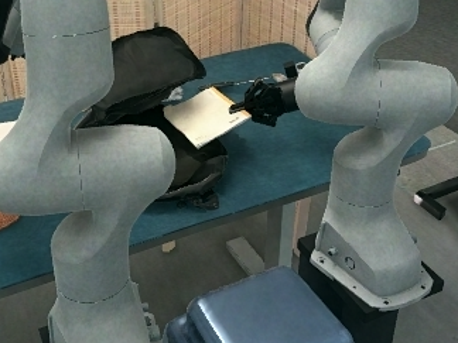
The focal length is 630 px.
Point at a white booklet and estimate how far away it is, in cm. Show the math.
Location: (198, 122)
Edge pixels: (178, 129), (231, 100)
Span in the image = √((231 − 178)² + (129 − 100)²) = 60 px
Real span ≈ 14.7 cm
Distance from the camera = focal length × real span ÷ span in the image = 630 × 14.7 ÷ 60 = 154.3 cm
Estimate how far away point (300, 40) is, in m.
2.010
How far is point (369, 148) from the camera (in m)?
1.042
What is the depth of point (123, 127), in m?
0.844
